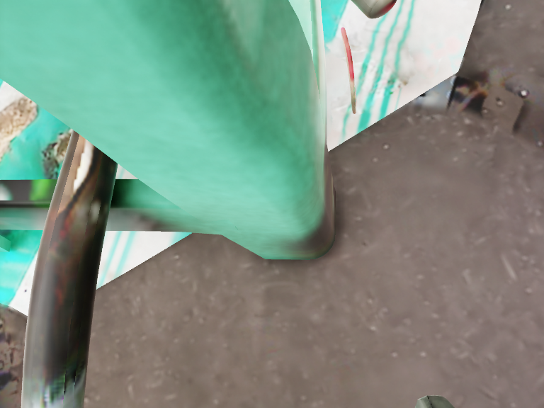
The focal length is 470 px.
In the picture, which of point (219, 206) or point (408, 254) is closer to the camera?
point (219, 206)

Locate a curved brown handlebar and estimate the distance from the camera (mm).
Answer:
(74, 243), 222 mm

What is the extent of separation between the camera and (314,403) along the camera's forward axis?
33.6 centimetres

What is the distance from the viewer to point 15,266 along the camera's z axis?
395mm

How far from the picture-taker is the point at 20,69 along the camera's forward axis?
123 millimetres

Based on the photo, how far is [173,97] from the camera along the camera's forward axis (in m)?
0.136

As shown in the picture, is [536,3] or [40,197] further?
[536,3]

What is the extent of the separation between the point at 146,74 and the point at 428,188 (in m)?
0.292

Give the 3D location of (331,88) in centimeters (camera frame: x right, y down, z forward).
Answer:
(5.0, -9.7, 39.6)

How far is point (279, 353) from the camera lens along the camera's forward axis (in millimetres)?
349

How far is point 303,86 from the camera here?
0.653 ft

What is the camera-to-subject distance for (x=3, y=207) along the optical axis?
262 millimetres

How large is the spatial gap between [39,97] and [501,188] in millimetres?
334

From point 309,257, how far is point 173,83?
0.812ft

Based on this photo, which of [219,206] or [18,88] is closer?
[18,88]

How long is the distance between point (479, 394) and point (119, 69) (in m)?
0.325

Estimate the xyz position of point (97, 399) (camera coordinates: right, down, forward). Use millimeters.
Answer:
(-134, 150, 360)

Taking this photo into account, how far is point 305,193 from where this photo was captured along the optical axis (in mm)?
227
